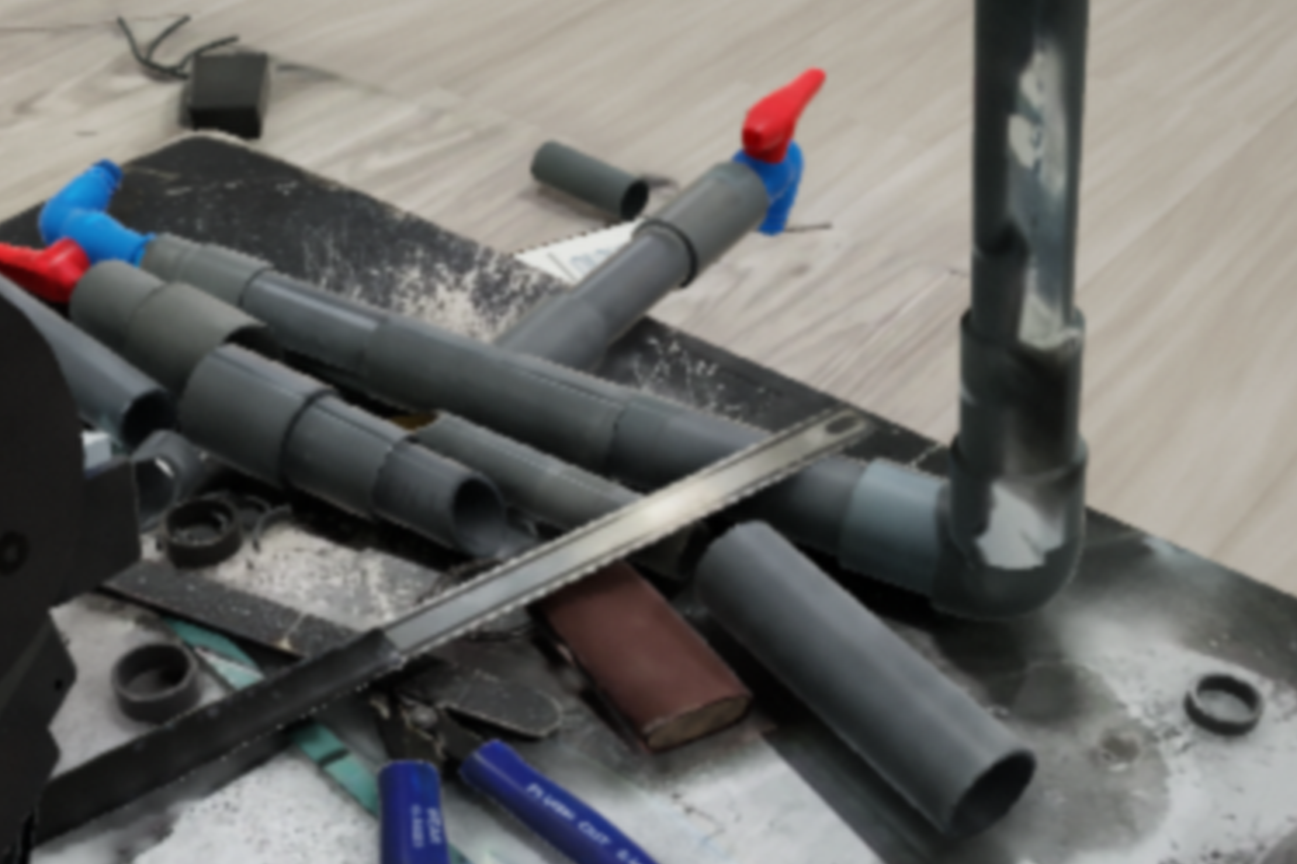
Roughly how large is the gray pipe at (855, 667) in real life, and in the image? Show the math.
True size ≈ 12.2 cm
Endpoints: (718, 539), (1009, 811)
Apparent size = √((1009 − 718)² + (811 − 539)²) = 398 px
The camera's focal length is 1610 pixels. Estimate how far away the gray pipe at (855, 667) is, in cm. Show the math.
Depth = focal length × true size ÷ apparent size = 1610 × 12.2 ÷ 398 = 49.4 cm
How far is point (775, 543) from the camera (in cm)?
51.2
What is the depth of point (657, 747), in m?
0.486
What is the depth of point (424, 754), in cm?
48.6
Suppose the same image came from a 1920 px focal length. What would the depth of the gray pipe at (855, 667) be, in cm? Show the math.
Depth = focal length × true size ÷ apparent size = 1920 × 12.2 ÷ 398 = 58.9 cm
